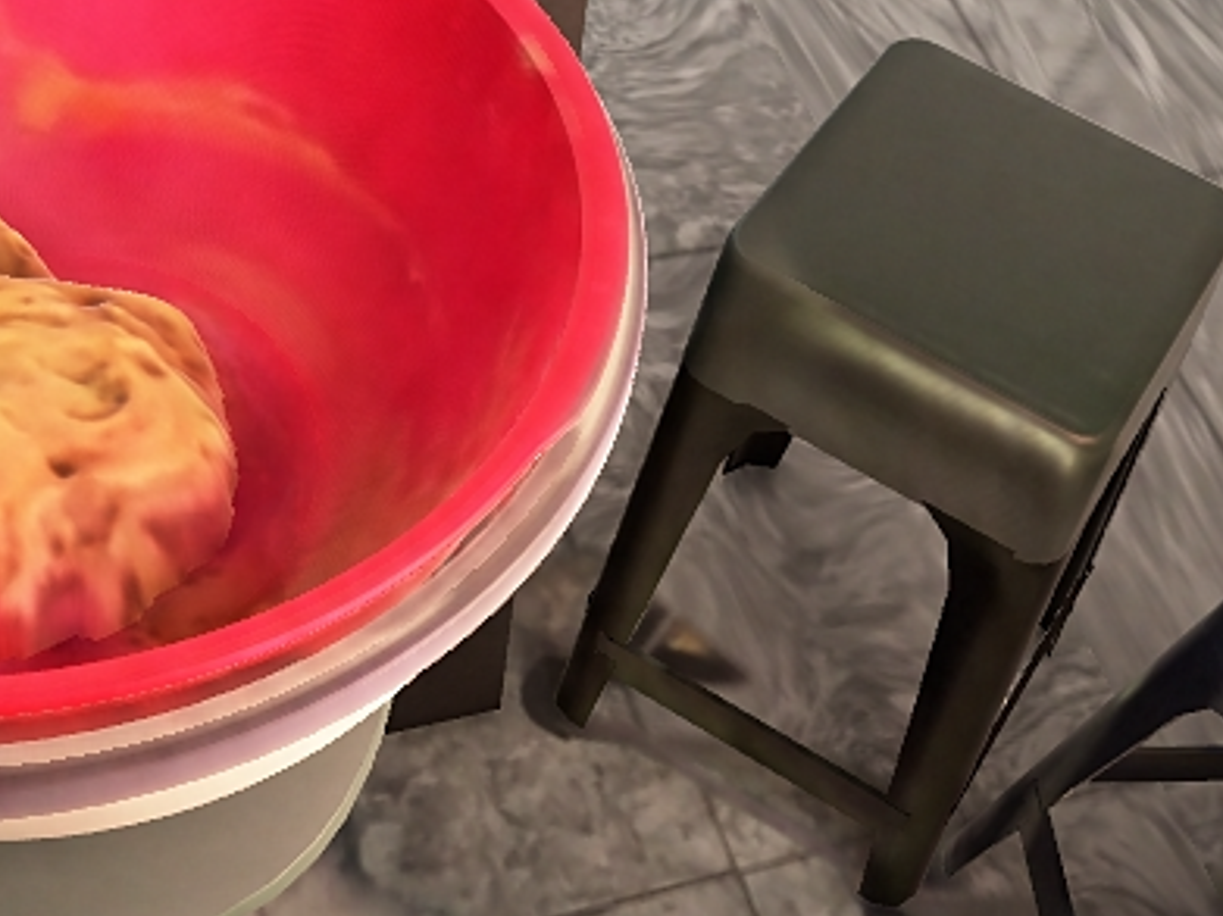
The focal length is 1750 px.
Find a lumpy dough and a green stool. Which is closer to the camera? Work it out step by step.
Lumpy dough: at (95, 423), depth ≈ 38.7 cm
Green stool: at (1090, 267), depth ≈ 96.5 cm
Depths: 38.7 < 96.5
Answer: lumpy dough
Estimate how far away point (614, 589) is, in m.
1.182
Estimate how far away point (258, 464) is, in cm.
42.7
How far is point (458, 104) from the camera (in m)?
0.417
